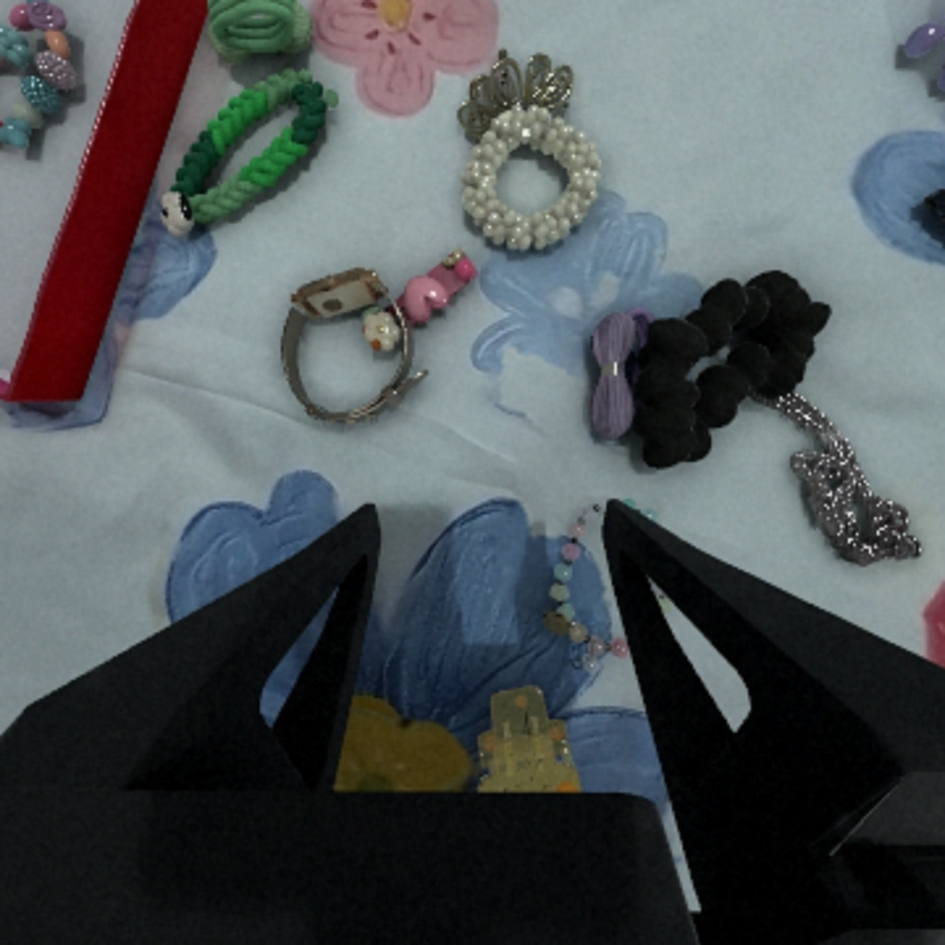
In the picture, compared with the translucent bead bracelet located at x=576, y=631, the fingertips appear higher.
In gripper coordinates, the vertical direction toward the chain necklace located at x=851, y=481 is down.
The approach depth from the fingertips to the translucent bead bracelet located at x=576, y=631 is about 0.015 m.
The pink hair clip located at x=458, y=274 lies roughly 0.115 m from the fingertips.
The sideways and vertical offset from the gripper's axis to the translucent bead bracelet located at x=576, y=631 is 0.040 m to the right and 0.080 m down.
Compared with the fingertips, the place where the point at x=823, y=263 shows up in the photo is higher.
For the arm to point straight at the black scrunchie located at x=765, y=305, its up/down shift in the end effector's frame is 0.046 m up.
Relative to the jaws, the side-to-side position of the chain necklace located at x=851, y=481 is 0.165 m to the right.
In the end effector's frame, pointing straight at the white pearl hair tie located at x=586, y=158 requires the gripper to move up.
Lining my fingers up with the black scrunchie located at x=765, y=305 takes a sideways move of 0.108 m to the right.
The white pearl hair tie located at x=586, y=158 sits 0.160 m from the gripper's fingertips.
